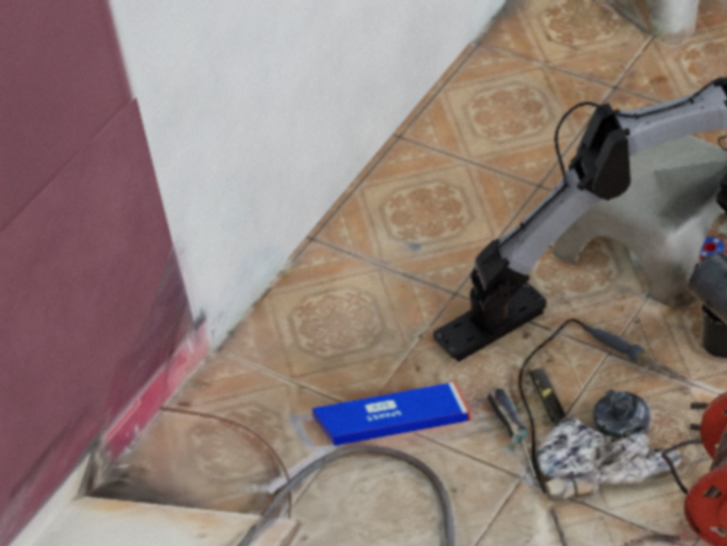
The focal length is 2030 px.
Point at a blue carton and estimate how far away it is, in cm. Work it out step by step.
Position in the image: (413, 415)
Edges: (321, 427), (463, 401)
Size in pixels = √((463 − 321)² + (427 − 401)²) = 144 px
Real size ≈ 23.8 cm
Distance from the camera = focal length × real size ÷ size in pixels = 2030 × 23.8 ÷ 144 = 335.5 cm
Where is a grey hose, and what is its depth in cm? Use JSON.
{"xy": [288, 488], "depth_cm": 326.7}
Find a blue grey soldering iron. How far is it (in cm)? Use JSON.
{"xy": [623, 348], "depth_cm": 341.5}
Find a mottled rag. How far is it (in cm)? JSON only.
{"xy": [593, 456], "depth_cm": 325.1}
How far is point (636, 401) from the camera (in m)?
3.310
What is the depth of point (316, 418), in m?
3.368
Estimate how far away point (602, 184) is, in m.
3.260
